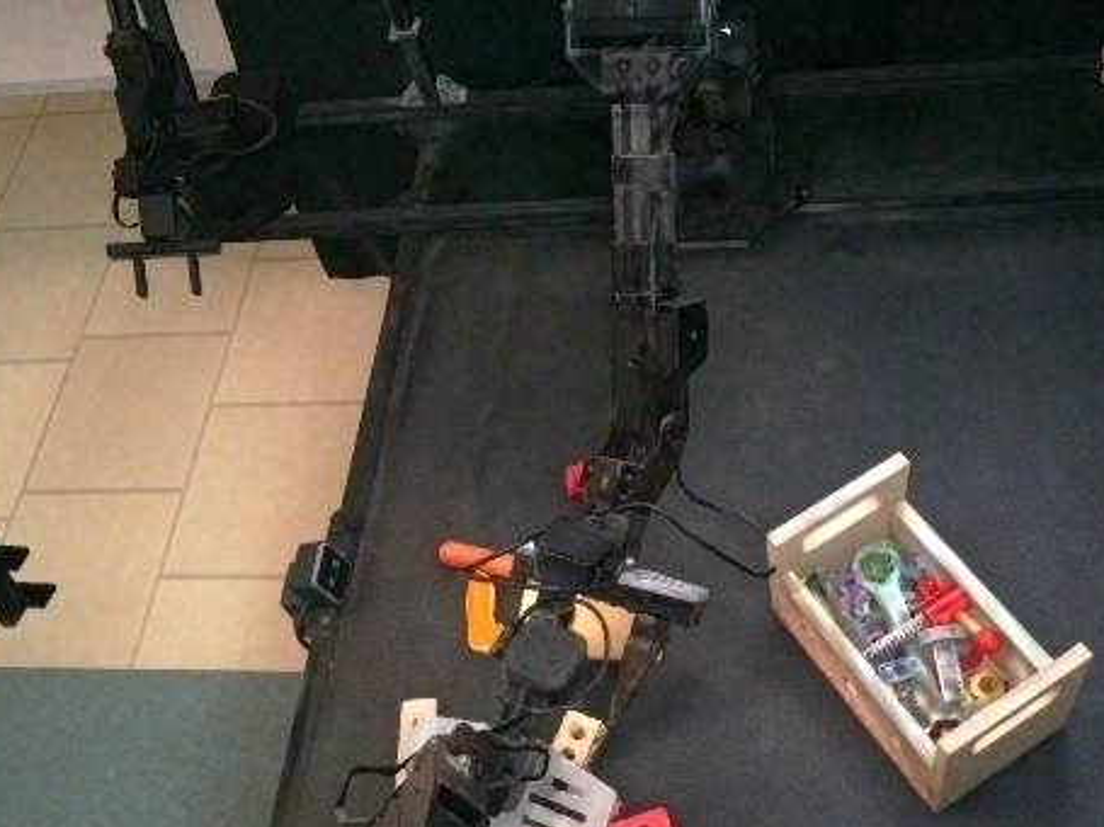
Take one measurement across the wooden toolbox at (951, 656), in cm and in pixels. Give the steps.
Real size: about 23.2 cm
Edges: (825, 497), (1026, 750)
Apparent size = sqrt((1026 - 825)^2 + (750 - 497)^2) = 323 px
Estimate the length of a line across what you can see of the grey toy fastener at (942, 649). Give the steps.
Real size: about 4.9 cm
Edges: (942, 625), (942, 693)
Apparent size = 693 - 625 = 68 px
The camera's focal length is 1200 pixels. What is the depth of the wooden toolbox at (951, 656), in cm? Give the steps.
Distance = focal length * real size / apparent size = 1200 * 23.2 / 323 = 86.2 cm
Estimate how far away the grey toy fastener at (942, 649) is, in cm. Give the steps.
Distance = focal length * real size / apparent size = 1200 * 4.9 / 68 = 86.5 cm
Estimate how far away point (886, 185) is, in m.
1.18
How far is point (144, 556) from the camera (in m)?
2.03
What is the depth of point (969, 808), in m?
0.88
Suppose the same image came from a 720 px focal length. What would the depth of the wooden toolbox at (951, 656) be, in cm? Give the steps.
Distance = focal length * real size / apparent size = 720 * 23.2 / 323 = 51.7 cm
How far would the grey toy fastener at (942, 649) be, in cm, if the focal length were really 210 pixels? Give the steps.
Distance = focal length * real size / apparent size = 210 * 4.9 / 68 = 15.1 cm
